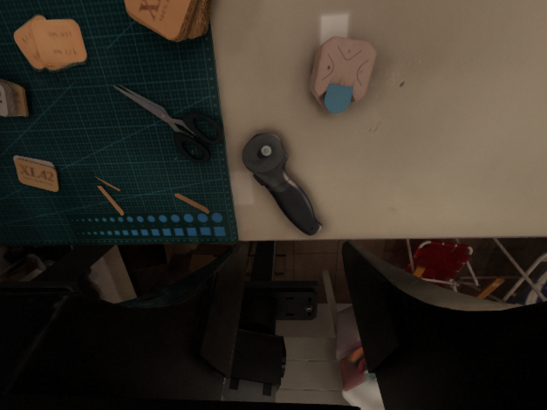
Question: what is distance of the red folding chair @ <436, 257> to the camera
[A] 3.354 m
[B] 2.155 m
[C] 5.218 m
[D] 1.385 m
Answer: D

Question: Which of point <163, 55> and point <262, 290> is at the greater distance from the camera?
[A] point <262, 290>
[B] point <163, 55>
Answer: A

Question: Let me know the depth of the card tag @ <65, 35>.
[A] 0.902 m
[B] 0.273 m
[C] 0.406 m
[D] 0.605 m
Answer: B

